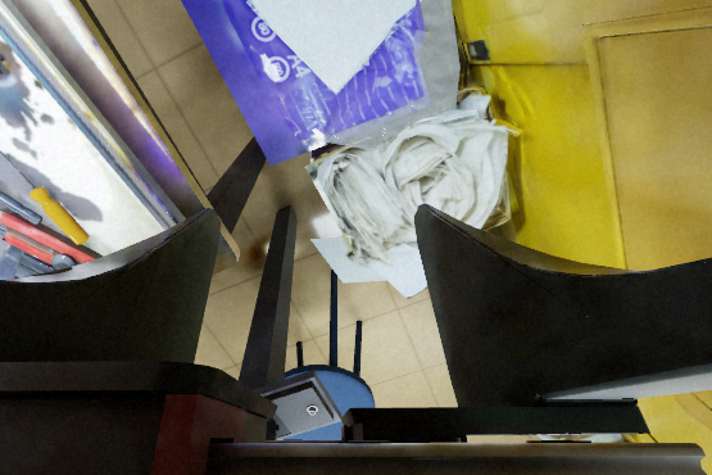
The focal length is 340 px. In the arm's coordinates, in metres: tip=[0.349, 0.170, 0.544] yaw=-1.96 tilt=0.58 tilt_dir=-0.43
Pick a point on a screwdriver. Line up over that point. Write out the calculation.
Screwdriver: at (40, 195)
Going straight down, the gripper lands at: (311, 98)
Gap right in the picture ~ -0.234 m
Gap up in the picture ~ -0.041 m
Picture right, in the arm's axes = (cos(yaw), sin(yaw)) = (cos(-1.96), sin(-1.96)) = (-0.379, -0.925)
Picture up, in the arm's axes = (-sin(yaw), cos(yaw)) = (0.925, -0.379)
Move = gap right * picture right + gap up * picture up = -0.234 * (-0.379, -0.925) + (-0.041) * (0.925, -0.379) = (0.051, 0.232) m
Goal = tip + move = (0.349, 0.170) + (0.051, 0.232) = (0.400, 0.402) m
Length of the move = sqrt(0.051**2 + 0.232**2) = 0.238 m
Lined up before moving (within 0.02 m)? 0.238 >= 0.02, so no
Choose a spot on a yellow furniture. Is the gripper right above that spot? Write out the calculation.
Yellow furniture: at (674, 93)
Going straight down, the gripper lands at: (311, 98)
Gap right in the picture ~ 0.333 m
Gap up in the picture ~ 0.020 m
Picture right, in the arm's axes = (cos(yaw), sin(yaw)) = (cos(-1.96), sin(-1.96)) = (-0.379, -0.925)
Picture up, in the arm's axes = (-sin(yaw), cos(yaw)) = (0.925, -0.379)
Move = gap right * picture right + gap up * picture up = 0.333 * (-0.379, -0.925) + 0.020 * (0.925, -0.379) = (-0.108, -0.316) m
Goal = tip + move = (0.349, 0.170) + (-0.108, -0.316) = (0.241, -0.146) m
Length of the move = sqrt((-0.108)**2 + (-0.316)**2) = 0.334 m
Lined up (within 0.02 m)? 0.334 >= 0.02, so no
